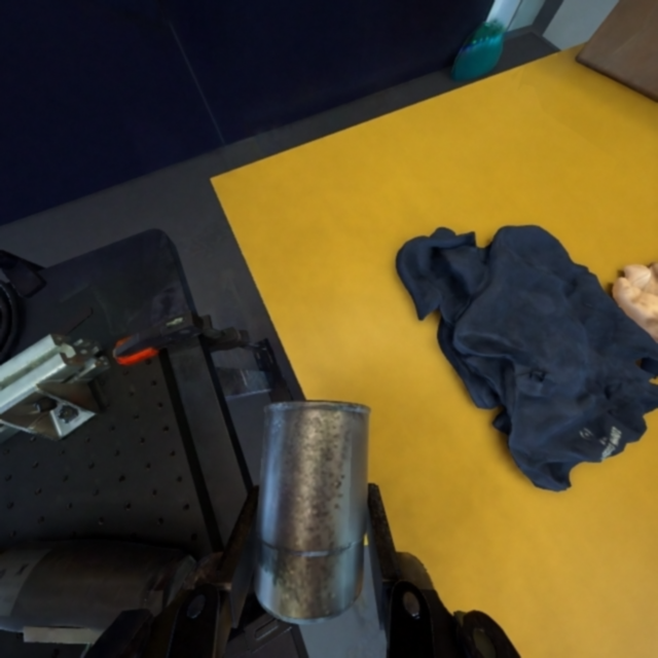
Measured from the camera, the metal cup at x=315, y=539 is 7.3 cm away.
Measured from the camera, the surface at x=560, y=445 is 18.8 cm away.
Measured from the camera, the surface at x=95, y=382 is 21.5 cm away.
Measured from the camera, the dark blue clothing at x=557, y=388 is 19.9 cm away.
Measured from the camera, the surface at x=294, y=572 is 7.0 cm away.
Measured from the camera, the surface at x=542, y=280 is 22.7 cm away.
